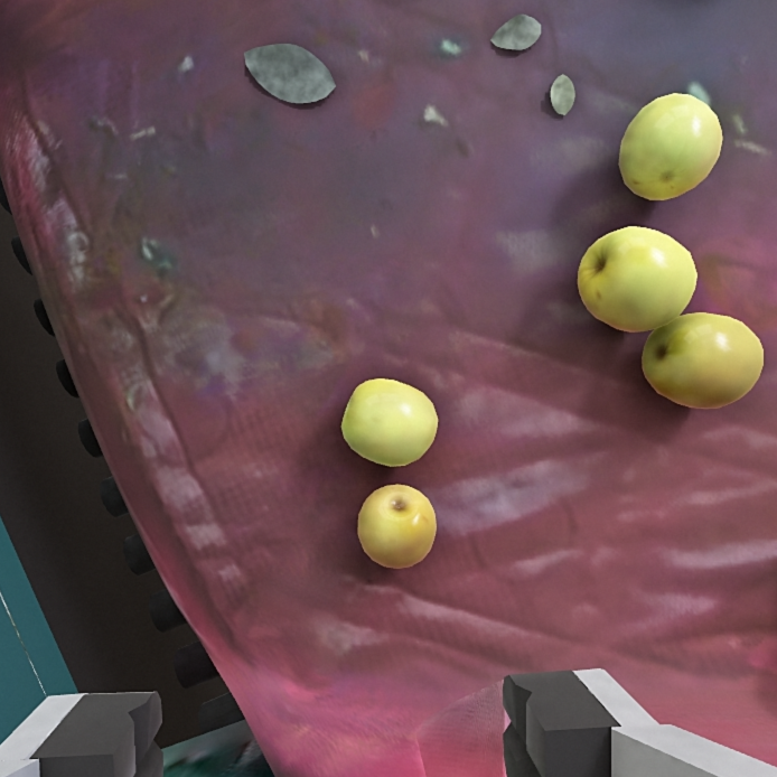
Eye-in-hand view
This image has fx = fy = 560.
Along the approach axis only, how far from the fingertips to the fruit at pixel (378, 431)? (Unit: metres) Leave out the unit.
0.101
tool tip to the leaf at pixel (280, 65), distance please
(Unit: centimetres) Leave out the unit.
22.1
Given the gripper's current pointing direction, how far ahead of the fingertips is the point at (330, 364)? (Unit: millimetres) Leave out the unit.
133
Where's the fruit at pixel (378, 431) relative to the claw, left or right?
right
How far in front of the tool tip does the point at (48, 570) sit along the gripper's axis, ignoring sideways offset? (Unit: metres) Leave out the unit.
0.212
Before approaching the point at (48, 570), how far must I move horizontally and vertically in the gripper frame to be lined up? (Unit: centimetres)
left 14.8, then down 3.9
